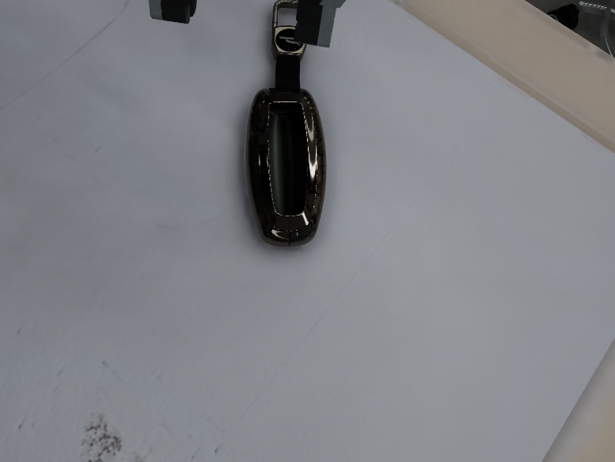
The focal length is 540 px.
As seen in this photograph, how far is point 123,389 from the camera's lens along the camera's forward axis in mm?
245

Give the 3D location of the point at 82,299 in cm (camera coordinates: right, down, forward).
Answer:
(-10.8, 3.3, 25.8)

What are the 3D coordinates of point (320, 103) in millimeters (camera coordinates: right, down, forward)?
(7, -73, 310)

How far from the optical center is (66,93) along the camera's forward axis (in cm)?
29.7

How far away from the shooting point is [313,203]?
0.269 metres

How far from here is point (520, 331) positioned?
0.898ft

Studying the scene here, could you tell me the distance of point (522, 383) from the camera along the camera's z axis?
26.4 centimetres

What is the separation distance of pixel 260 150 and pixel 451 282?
0.389ft

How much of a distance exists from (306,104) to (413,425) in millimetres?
169

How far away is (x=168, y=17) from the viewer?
21.2 cm

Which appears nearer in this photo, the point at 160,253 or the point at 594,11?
the point at 160,253

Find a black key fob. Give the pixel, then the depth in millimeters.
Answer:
[294, 133], 298 millimeters

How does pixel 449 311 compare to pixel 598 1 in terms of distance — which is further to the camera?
pixel 598 1

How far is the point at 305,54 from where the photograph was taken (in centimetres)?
32.1

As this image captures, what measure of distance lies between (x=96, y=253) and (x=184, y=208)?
49 mm

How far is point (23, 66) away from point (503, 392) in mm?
307

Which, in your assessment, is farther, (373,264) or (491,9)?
(491,9)

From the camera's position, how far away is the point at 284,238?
0.871ft
